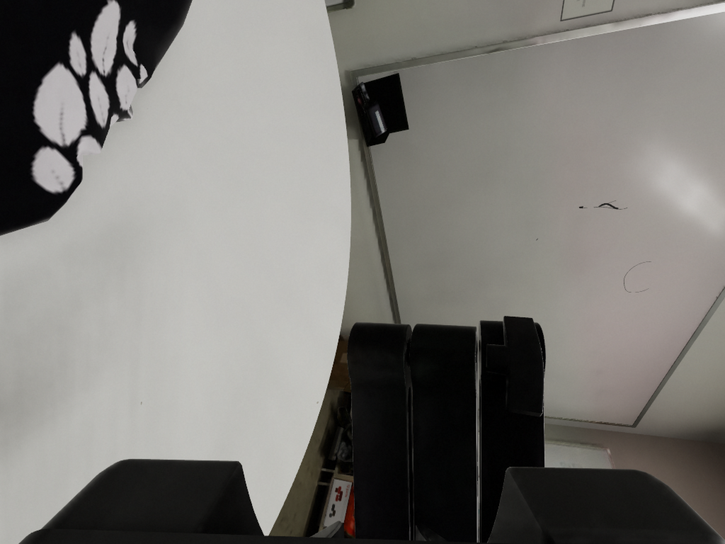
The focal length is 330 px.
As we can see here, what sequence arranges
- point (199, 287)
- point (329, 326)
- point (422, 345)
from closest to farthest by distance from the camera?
point (422, 345)
point (199, 287)
point (329, 326)

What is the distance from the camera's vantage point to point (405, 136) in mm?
1328

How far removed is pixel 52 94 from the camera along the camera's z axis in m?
0.130

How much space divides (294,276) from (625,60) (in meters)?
1.281

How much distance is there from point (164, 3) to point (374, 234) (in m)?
1.523

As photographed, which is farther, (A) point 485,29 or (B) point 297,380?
(A) point 485,29

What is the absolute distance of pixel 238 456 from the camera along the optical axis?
32.7 cm

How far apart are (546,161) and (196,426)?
1.426 meters

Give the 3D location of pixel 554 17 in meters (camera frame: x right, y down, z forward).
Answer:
(0.589, -0.783, 1.014)

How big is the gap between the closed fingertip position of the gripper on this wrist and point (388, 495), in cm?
1.3

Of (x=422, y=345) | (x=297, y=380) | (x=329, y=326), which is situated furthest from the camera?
(x=329, y=326)

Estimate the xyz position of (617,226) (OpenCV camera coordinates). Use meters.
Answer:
(1.065, -0.191, 1.381)

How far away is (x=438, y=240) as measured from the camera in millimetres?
1616

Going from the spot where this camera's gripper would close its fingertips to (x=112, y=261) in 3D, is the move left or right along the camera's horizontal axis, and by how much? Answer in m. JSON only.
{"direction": "left", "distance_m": 0.165}

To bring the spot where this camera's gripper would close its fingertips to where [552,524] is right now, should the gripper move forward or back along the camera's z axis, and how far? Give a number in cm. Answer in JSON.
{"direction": "back", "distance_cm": 9.5}

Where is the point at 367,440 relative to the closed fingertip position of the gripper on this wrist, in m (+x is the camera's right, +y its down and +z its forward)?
(-0.005, -0.033, 0.007)

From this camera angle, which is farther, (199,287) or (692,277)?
(692,277)

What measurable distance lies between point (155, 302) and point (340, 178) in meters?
0.422

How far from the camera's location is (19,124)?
0.120m

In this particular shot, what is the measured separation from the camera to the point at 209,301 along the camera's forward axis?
0.289 m

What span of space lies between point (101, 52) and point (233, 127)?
17.0cm

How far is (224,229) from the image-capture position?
0.307 m

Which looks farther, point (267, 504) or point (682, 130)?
point (682, 130)

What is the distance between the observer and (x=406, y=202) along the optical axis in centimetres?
152.1

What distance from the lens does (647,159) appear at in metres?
1.198

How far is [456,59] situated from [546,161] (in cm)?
51.4

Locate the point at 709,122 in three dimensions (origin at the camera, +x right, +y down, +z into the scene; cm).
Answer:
(114.8, -49.2, 109.0)
